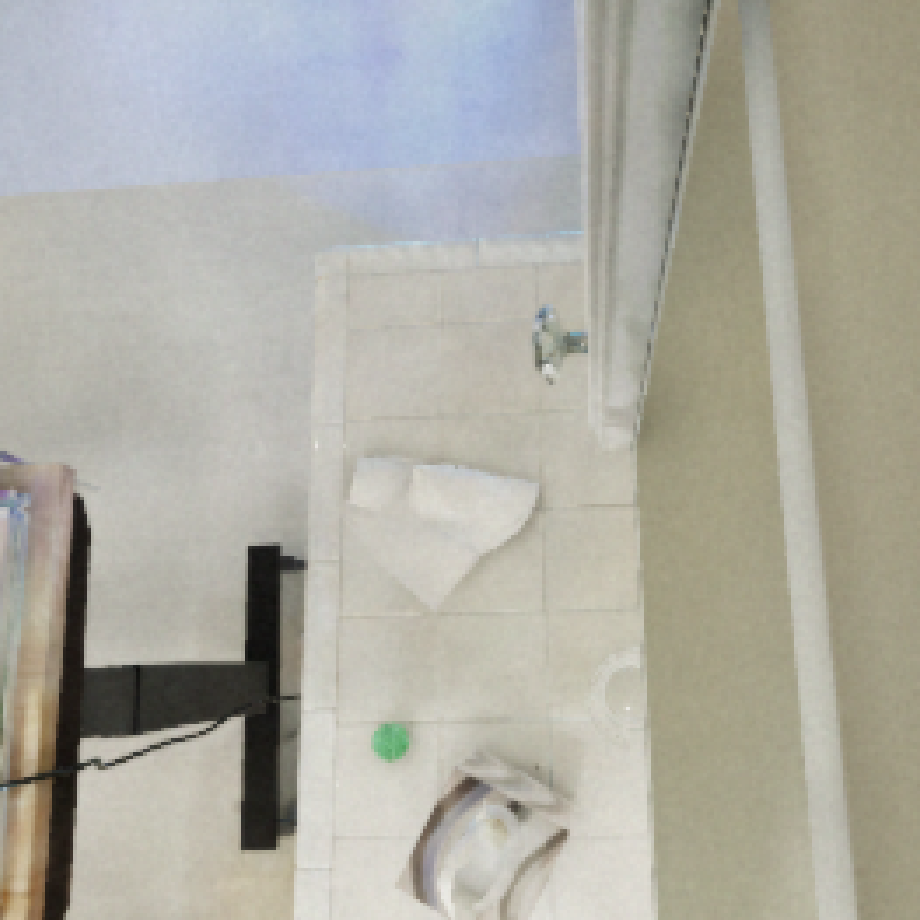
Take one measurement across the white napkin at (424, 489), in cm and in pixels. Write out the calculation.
Actual size ≈ 15.6 cm
Opposite edges: (390, 455), (487, 552)
Size in pixels = √((487 - 390)² + (552 - 455)²) = 137 px
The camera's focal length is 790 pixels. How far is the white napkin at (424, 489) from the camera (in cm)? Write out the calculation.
Depth = focal length × actual size / size in pixels = 790 × 15.6 / 137 = 90.0 cm
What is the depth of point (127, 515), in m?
1.877
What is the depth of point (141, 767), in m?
1.749
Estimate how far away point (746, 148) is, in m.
0.390
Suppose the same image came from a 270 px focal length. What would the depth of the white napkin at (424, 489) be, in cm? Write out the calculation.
Depth = focal length × actual size / size in pixels = 270 × 15.6 / 137 = 30.7 cm
